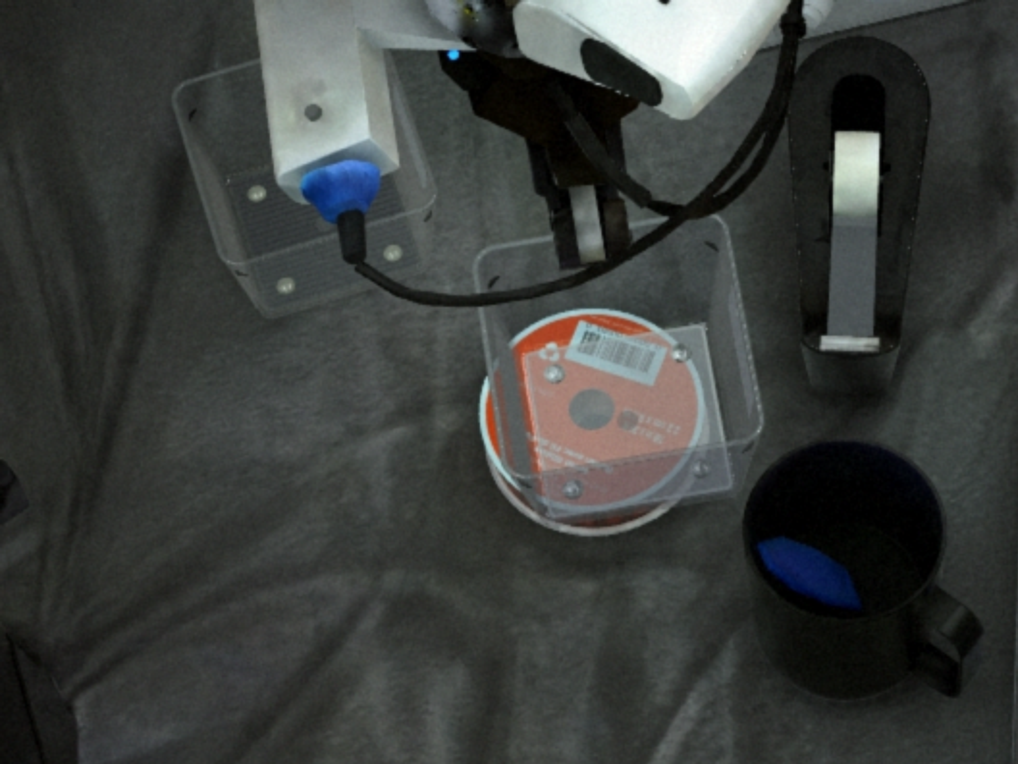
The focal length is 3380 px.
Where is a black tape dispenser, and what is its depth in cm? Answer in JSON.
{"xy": [858, 83], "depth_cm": 152.0}
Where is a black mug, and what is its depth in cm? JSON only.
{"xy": [874, 514], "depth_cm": 143.9}
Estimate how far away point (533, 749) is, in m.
1.445
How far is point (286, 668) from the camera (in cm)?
146.8
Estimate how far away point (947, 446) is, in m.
1.499
